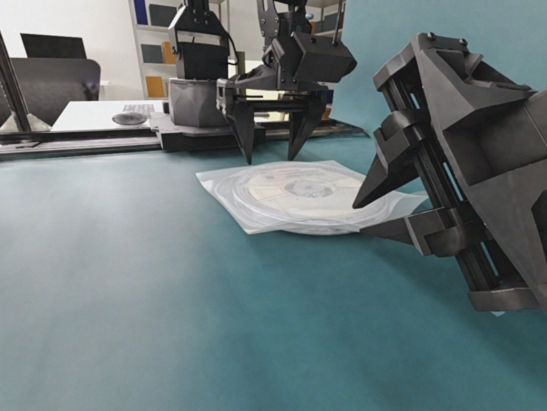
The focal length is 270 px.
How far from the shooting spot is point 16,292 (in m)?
0.17

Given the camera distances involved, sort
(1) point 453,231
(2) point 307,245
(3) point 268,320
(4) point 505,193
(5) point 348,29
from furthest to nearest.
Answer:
1. (5) point 348,29
2. (2) point 307,245
3. (3) point 268,320
4. (1) point 453,231
5. (4) point 505,193

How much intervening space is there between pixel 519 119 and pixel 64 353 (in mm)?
246

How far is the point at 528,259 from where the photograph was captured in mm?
114

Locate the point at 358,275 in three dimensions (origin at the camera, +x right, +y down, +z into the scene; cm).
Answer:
(6.3, 5.2, 19.9)

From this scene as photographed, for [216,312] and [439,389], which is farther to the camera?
[216,312]

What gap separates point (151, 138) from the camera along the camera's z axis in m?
0.58

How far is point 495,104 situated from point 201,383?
18.2cm

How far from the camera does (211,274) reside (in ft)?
0.64

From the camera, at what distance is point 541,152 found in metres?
0.12

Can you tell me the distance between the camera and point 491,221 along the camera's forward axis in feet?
0.40

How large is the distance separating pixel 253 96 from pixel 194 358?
0.30 m

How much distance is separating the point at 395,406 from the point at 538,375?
0.08 meters

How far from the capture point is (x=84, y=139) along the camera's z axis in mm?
544

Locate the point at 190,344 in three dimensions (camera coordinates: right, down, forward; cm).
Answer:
(-4.4, 7.4, 14.4)

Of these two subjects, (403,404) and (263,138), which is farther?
(263,138)

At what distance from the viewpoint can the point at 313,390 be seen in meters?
0.12
